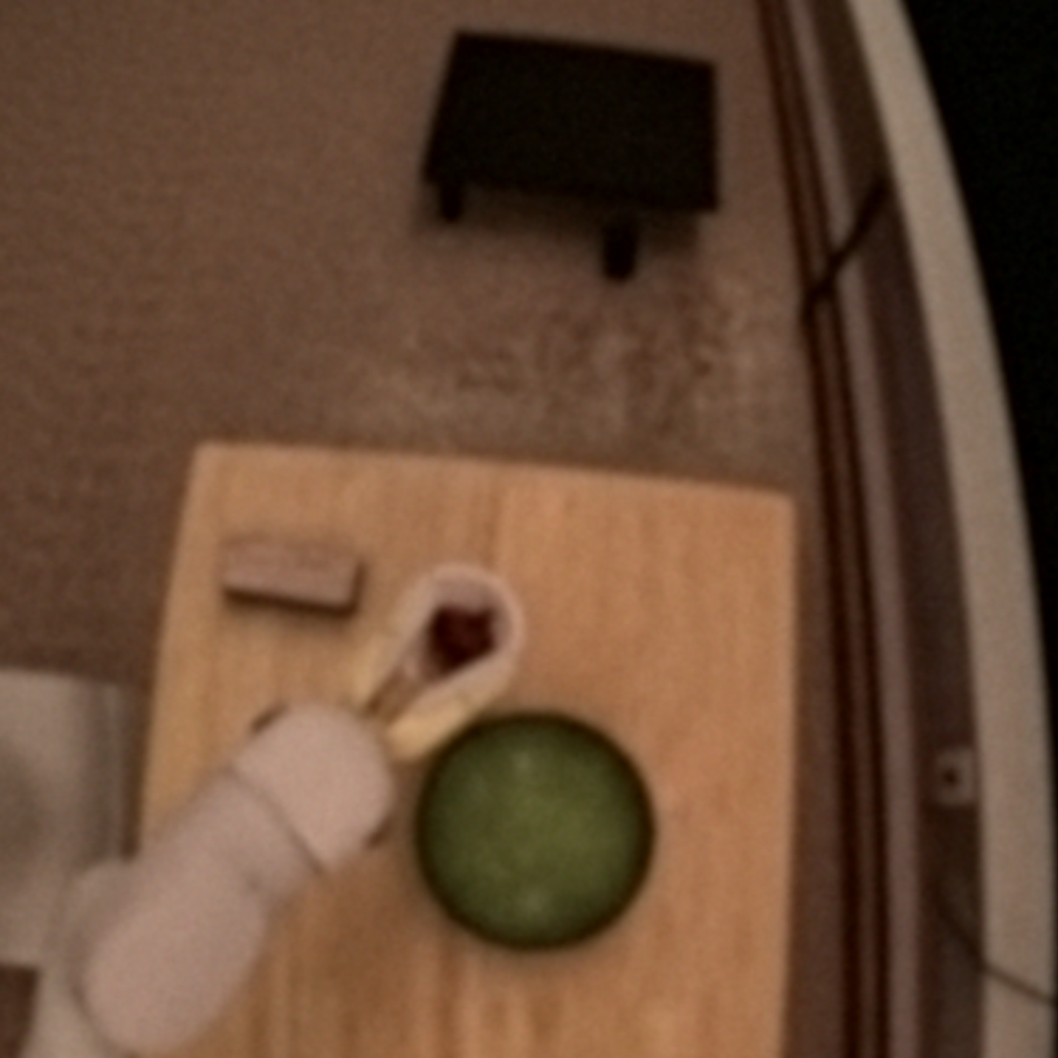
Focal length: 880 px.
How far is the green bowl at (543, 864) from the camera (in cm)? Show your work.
Physical size ≈ 20.6 cm
Opposite edges: (536, 710), (536, 952)
Apparent size = 952 - 710 = 242 px
Distance = focal length × physical size / apparent size = 880 × 20.6 / 242 = 74.9 cm
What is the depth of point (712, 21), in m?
1.600
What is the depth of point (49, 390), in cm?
119.6
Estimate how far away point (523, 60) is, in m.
1.312
